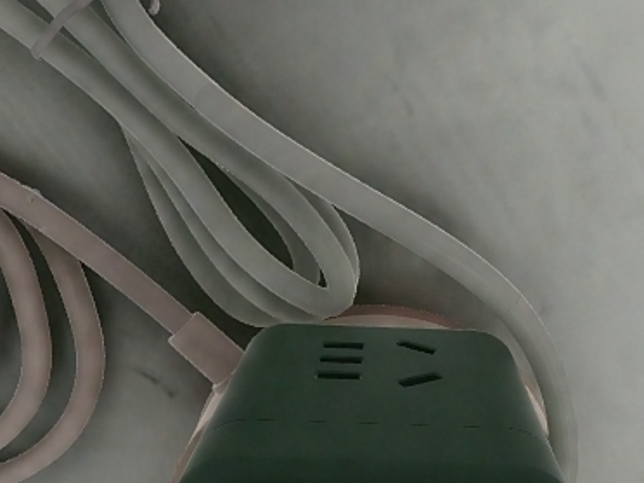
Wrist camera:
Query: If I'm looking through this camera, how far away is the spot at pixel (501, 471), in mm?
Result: 84mm
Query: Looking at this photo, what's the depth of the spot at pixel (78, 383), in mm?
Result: 176mm
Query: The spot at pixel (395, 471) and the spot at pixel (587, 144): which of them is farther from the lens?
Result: the spot at pixel (587, 144)
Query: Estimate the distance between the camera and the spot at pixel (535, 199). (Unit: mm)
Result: 157mm
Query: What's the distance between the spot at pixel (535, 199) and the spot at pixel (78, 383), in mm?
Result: 127mm
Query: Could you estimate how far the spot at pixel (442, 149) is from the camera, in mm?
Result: 157mm
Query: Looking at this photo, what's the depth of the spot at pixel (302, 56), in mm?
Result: 155mm
